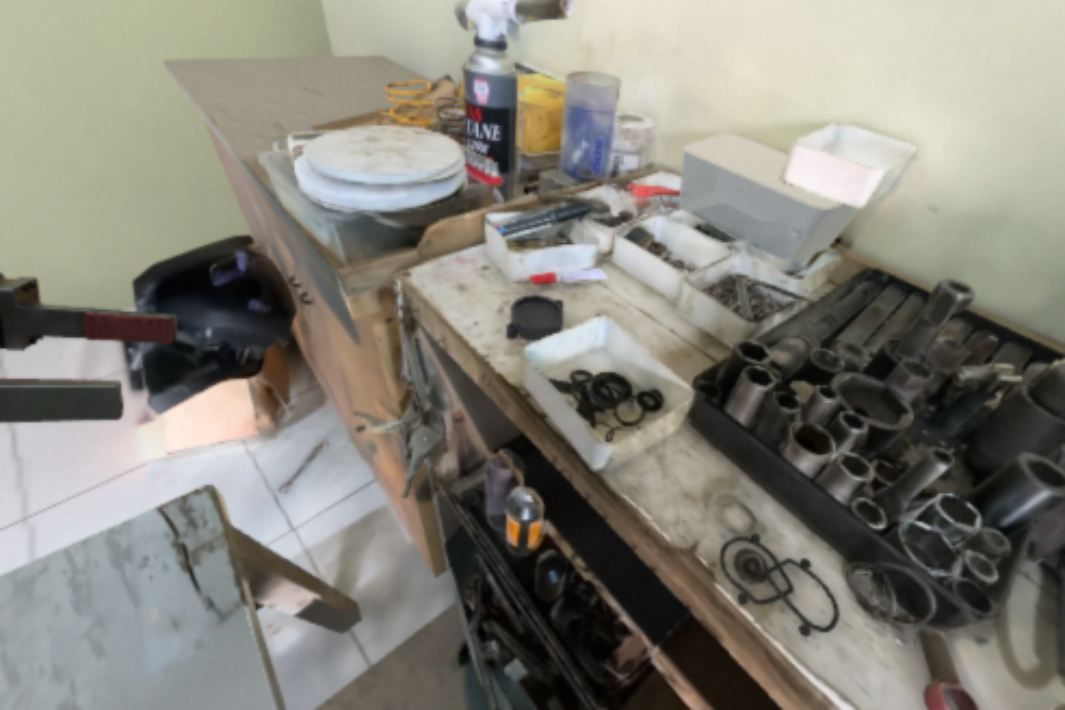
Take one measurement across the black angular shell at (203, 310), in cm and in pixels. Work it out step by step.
True size ≈ 30.4 cm
Edges: (181, 253), (232, 380)
Apparent size = √((232 - 181)² + (380 - 253)²) = 137 px
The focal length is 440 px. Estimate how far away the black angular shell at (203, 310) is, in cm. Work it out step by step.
Depth = focal length × true size / apparent size = 440 × 30.4 / 137 = 97.6 cm
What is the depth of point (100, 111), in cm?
131.2
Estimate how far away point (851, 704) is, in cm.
23.2
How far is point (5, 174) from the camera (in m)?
1.26
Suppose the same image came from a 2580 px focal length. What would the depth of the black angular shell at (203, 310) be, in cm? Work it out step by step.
Depth = focal length × true size / apparent size = 2580 × 30.4 / 137 = 572.5 cm
